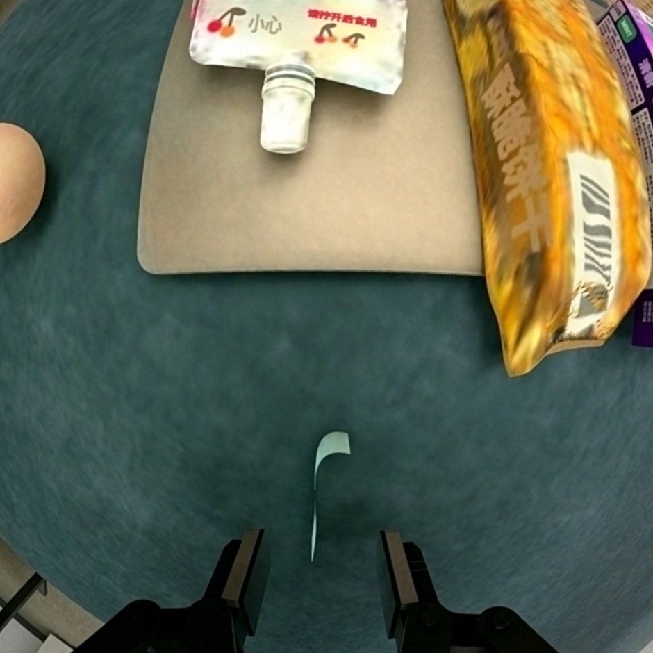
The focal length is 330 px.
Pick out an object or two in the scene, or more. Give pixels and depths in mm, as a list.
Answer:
- golden orange snack package (569, 139): 69 mm
- pale curved strip (342, 444): 126 mm

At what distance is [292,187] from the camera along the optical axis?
111mm

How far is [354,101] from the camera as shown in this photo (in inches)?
4.18

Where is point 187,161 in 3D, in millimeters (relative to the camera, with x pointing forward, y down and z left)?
(110, -64, 54)

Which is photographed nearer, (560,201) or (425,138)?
(560,201)

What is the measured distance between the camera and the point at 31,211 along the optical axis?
0.360ft

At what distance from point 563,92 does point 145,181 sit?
15.7 centimetres

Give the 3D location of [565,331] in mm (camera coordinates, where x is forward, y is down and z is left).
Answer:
(95, 2, -84)

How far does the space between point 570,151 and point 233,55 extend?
0.378 ft

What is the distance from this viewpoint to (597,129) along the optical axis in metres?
0.068

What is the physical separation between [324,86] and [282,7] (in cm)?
3.7

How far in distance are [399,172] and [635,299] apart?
10.0 cm

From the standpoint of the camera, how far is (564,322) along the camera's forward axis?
0.302ft

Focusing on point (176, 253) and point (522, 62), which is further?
point (176, 253)

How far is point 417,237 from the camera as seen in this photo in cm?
11.3

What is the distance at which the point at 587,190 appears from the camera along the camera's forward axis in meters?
0.072

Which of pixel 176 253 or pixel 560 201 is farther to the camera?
pixel 176 253

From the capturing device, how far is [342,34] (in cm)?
8.1
